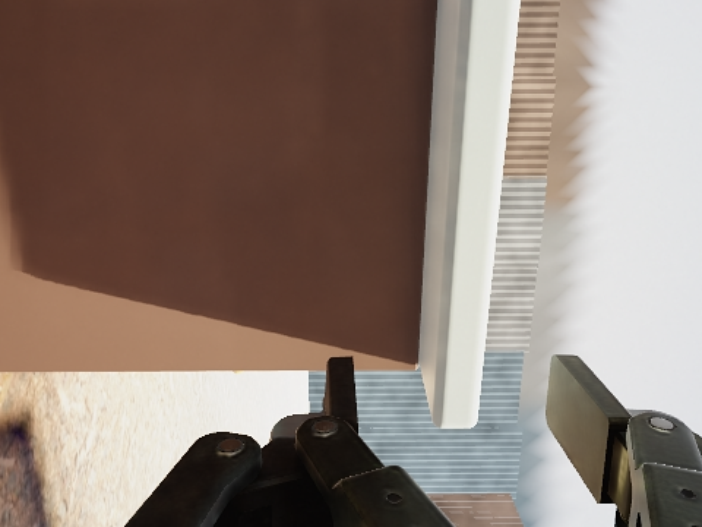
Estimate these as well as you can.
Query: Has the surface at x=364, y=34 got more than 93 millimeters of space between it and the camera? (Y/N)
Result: Y
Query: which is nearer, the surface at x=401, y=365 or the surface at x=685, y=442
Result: the surface at x=685, y=442
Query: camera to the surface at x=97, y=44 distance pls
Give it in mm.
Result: 184 millimeters
